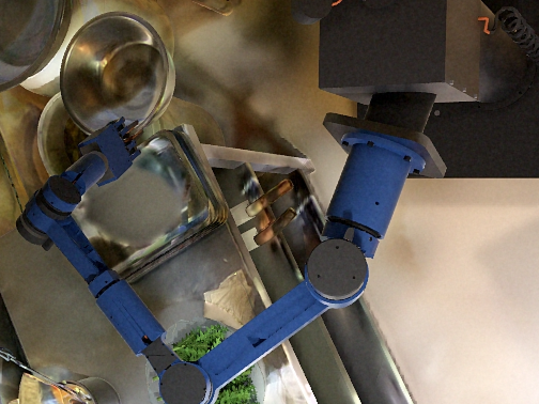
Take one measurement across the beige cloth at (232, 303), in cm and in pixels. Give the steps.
Physical size: about 9.6 cm
Opposite edges: (210, 318), (247, 294)
Size in the image = sqrt((247 - 210)^2 + (318 - 294)^2) = 44 px
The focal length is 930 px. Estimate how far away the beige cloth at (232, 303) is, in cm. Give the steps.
Distance = focal length * physical size / size in the image = 930 * 9.6 / 44 = 202.9 cm
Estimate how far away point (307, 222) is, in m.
2.525
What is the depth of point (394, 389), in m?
2.416
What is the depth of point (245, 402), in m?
1.891
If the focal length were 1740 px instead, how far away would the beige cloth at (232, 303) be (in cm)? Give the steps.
Distance = focal length * physical size / size in the image = 1740 * 9.6 / 44 = 379.6 cm
